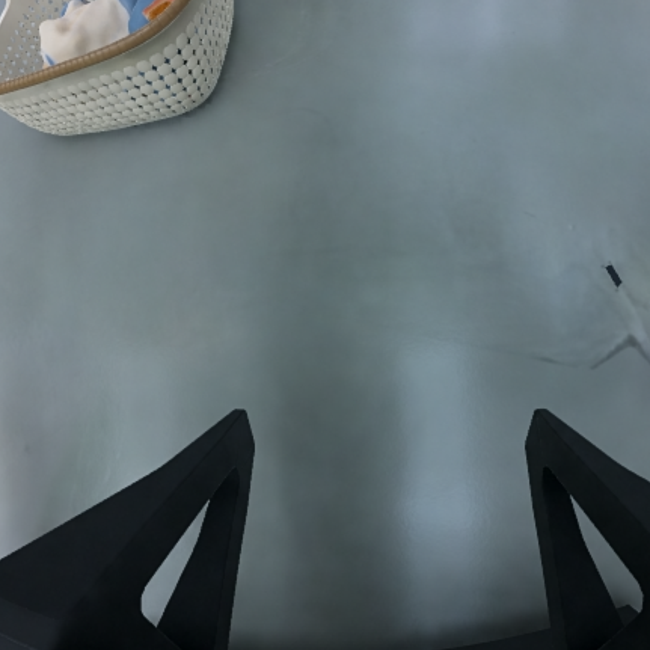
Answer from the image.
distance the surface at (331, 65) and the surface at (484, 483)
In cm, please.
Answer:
44.0 centimetres
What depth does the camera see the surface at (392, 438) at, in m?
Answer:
0.376 metres
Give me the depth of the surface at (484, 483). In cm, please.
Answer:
36.1 centimetres
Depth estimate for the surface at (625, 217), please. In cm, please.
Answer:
37.1 centimetres
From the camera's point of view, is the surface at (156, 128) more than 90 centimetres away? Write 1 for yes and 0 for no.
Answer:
0
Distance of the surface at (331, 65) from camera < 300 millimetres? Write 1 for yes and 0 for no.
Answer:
0
